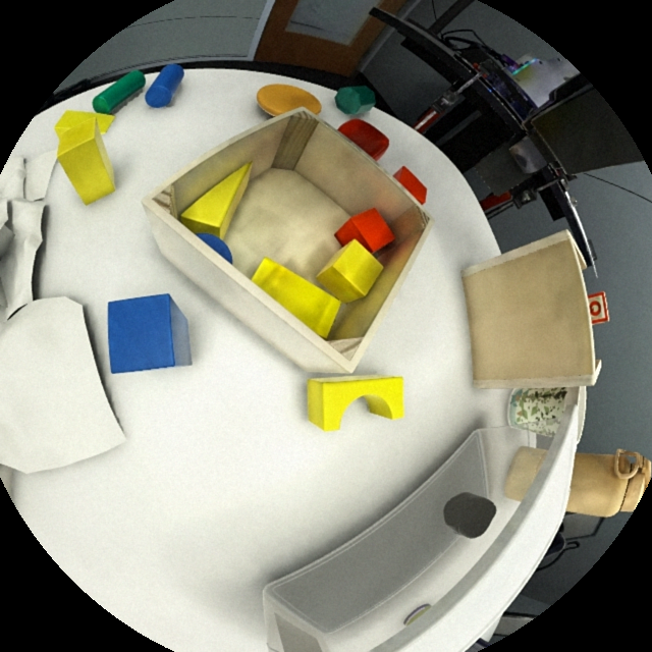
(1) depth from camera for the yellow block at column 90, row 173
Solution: 9.0 cm
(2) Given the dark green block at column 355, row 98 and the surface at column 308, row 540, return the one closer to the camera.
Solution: the surface at column 308, row 540
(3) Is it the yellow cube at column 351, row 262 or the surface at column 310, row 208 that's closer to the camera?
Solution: the yellow cube at column 351, row 262
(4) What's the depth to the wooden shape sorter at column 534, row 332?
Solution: 17.7 cm
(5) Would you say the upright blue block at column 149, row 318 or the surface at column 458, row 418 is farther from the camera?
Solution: the surface at column 458, row 418
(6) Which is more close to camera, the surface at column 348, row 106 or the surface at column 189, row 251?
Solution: the surface at column 189, row 251
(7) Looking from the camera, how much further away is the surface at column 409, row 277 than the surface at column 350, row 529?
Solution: 6.3 cm
